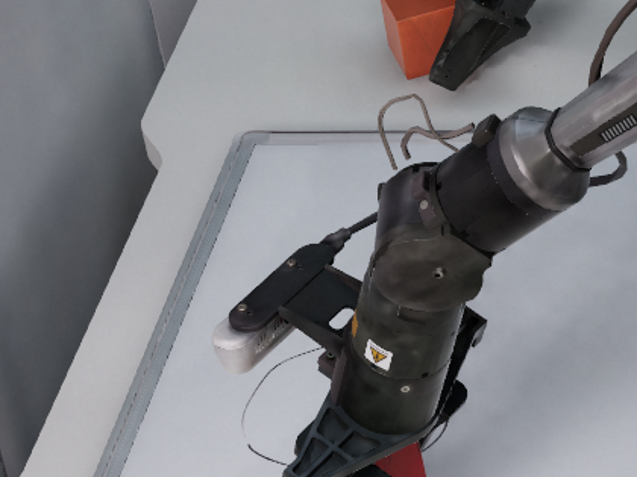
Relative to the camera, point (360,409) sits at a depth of 7.0 feet.
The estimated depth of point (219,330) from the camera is 7.1 feet.
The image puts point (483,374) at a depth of 7.9 feet.
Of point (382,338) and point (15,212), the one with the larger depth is point (15,212).
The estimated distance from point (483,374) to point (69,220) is 1.3 feet.
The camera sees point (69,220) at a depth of 8.8 feet.
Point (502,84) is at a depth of 8.8 feet.
